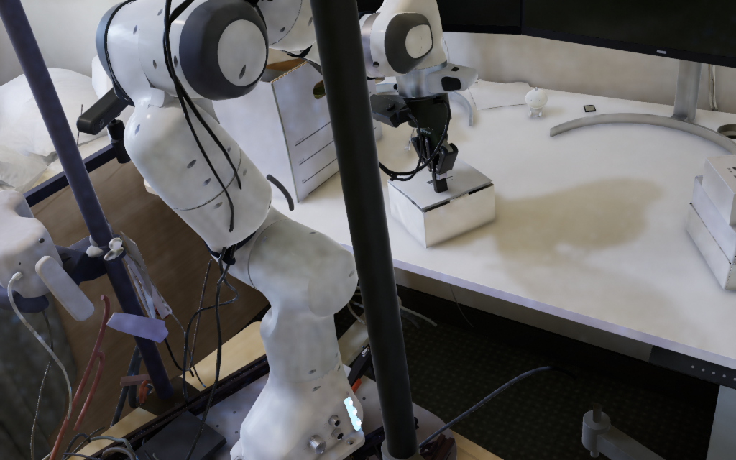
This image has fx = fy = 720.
<question>Which is at a greater distance from the camera, the spot at pixel (x=413, y=347) or the white box at (x=706, y=243)? Return JSON.</question>
<answer>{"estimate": "spot at pixel (x=413, y=347)"}</answer>
<question>what's the real distance the white box at (x=706, y=243) to the spot at pixel (x=413, y=347)
Measure in cm. Return JSON.</question>
<answer>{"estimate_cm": 136}</answer>
<question>Not the pixel distance, the real one: how far is the spot at pixel (x=4, y=0) from the spot at pixel (x=419, y=301) in cm? Return JSON.</question>
<answer>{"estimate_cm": 177}</answer>
<question>How much greater is the camera distance to the spot at pixel (x=520, y=450) than to the spot at pixel (x=4, y=0) in cm? Return JSON.</question>
<answer>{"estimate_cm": 108}</answer>
<question>For the spot at pixel (x=419, y=301) and the spot at pixel (x=673, y=412), which is farther from the camera? Return JSON.</question>
<answer>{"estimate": "spot at pixel (x=419, y=301)"}</answer>
<question>Say the depth of the spot at pixel (x=446, y=214). Measure in cm. Return JSON.</question>
<answer>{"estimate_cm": 126}</answer>
<question>Guess how far the spot at pixel (x=644, y=65) is from the lens. Measure in cm. Return JSON.</question>
<answer>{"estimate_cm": 161}</answer>
